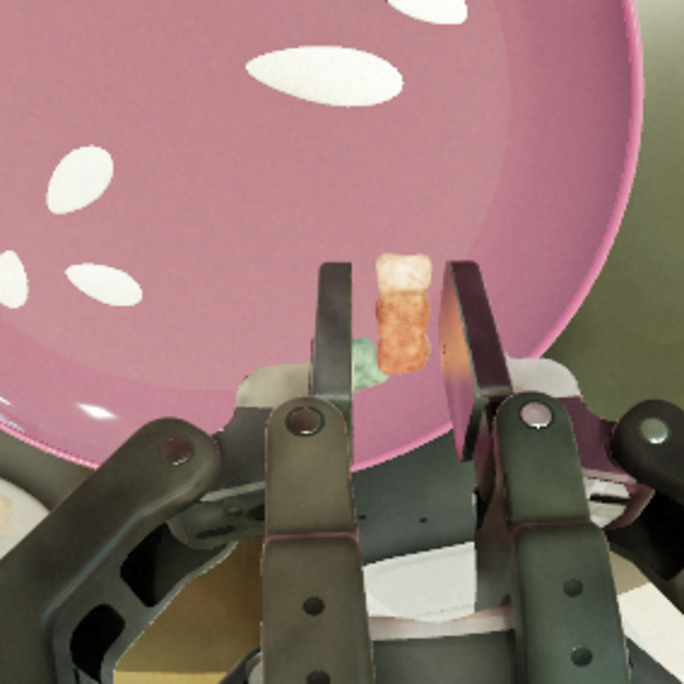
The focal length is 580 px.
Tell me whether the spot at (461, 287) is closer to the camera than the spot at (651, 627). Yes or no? Yes
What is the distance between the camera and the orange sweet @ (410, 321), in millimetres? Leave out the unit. 127
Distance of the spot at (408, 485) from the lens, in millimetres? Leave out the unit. 197
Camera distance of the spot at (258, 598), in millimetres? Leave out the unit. 279
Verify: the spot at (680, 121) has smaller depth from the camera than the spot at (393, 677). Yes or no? No
